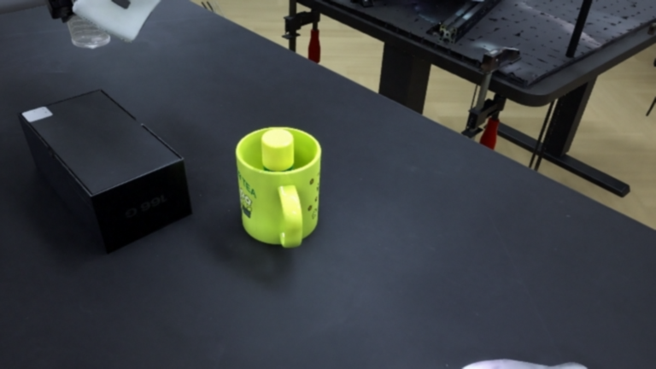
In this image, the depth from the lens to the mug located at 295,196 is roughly 0.51 m.
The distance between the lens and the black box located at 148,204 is 0.55 m.
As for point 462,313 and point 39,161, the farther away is point 39,161.
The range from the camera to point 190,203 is 0.59 m.
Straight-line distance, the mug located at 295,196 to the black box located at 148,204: 0.16 m.
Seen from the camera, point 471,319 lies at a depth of 0.50 m.
